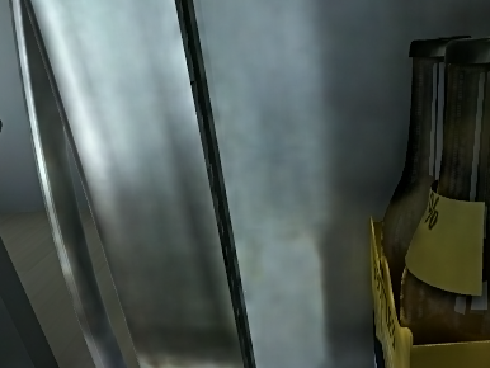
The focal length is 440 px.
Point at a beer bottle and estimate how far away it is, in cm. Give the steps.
Position in the image: (461, 297)
Endpoints: (460, 39), (476, 341)
Span in the image = √((476 − 460)² + (341 − 39)²) = 302 px
Real span ≈ 10.5 cm
Distance = focal length × real span / span in the image = 440 × 10.5 / 302 = 15.3 cm
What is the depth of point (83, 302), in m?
0.385
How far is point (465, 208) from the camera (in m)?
0.155
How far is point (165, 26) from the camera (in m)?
0.267
